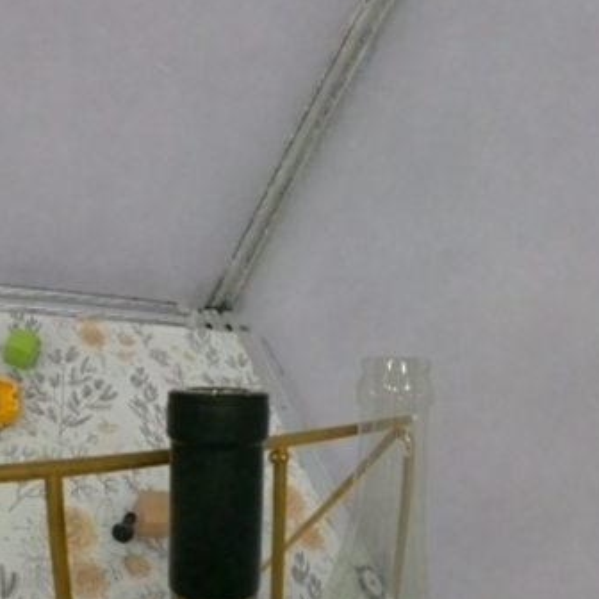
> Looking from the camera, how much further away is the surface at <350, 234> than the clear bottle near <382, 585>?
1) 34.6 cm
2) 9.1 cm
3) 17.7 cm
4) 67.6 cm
1)
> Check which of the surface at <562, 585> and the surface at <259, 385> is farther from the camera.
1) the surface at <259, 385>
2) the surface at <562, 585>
1)
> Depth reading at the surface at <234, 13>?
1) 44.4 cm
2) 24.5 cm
1)
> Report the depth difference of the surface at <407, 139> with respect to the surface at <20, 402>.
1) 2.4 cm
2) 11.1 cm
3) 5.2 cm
2)
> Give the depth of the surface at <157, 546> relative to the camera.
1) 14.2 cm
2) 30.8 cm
2)
